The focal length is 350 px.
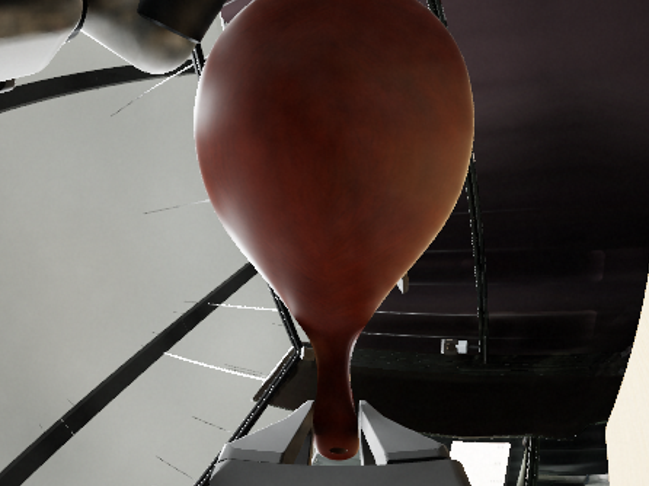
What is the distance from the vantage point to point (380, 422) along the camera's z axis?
11.9cm

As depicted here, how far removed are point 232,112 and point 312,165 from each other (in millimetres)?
23

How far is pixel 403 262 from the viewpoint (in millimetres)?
99

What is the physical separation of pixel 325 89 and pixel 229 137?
27 millimetres

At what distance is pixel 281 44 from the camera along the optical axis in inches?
2.75

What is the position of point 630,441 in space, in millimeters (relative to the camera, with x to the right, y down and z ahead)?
(484, 321, 349)

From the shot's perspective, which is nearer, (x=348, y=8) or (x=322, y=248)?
(x=348, y=8)

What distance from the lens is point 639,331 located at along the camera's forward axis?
394 mm

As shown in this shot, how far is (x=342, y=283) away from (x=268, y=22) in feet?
0.234

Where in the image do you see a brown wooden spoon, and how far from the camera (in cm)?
[355, 111], 7.3 cm

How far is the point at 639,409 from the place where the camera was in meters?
0.345

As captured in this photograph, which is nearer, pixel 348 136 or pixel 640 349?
pixel 348 136

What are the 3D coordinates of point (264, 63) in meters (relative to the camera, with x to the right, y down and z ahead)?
(-0.014, -0.040, 0.072)

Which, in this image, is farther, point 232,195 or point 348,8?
point 232,195

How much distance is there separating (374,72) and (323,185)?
0.029 meters

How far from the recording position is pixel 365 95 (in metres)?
0.072

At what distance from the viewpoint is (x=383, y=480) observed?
0.256ft

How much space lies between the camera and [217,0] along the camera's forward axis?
290 millimetres
